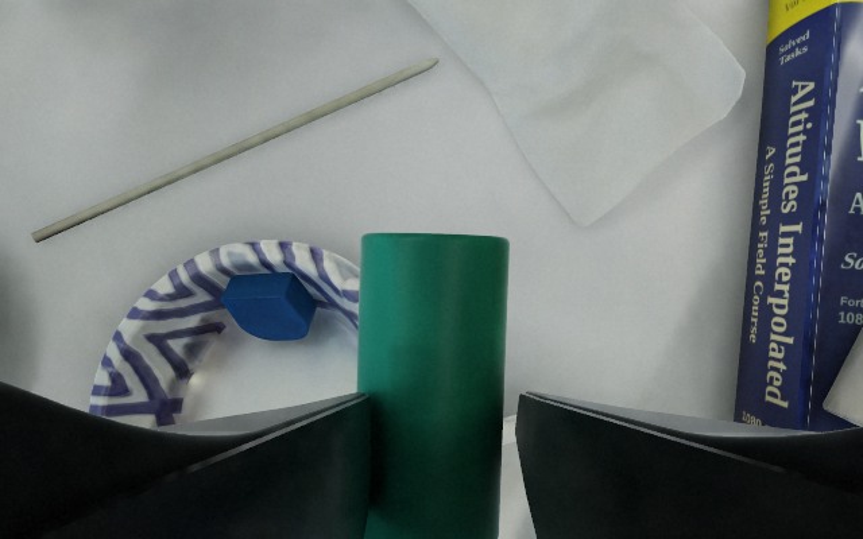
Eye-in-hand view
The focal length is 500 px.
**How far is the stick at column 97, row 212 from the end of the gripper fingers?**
~8.9 inches.

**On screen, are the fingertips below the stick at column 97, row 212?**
Yes.

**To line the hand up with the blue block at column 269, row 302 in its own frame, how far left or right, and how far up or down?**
Left 2.8 inches; down 1.7 inches.

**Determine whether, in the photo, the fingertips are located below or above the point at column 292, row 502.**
Above.

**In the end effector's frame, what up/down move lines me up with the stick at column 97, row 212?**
Down 1.0 inches.

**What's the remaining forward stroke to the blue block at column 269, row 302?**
~3.9 inches.

